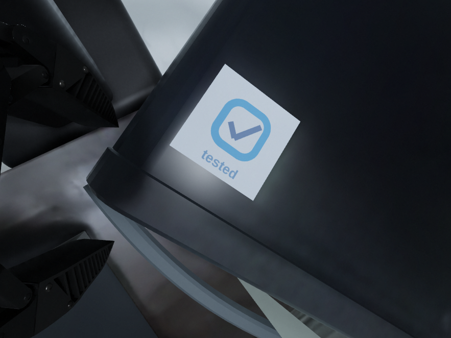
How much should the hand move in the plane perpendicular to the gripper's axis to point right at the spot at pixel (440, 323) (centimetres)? right by 24.7 and down by 10.2
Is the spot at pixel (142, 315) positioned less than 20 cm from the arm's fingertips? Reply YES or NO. NO.
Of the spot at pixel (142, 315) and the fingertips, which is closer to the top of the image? The fingertips.
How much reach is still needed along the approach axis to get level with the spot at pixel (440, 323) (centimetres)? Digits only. 1.4
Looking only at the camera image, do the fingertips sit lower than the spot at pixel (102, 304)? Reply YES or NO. NO.
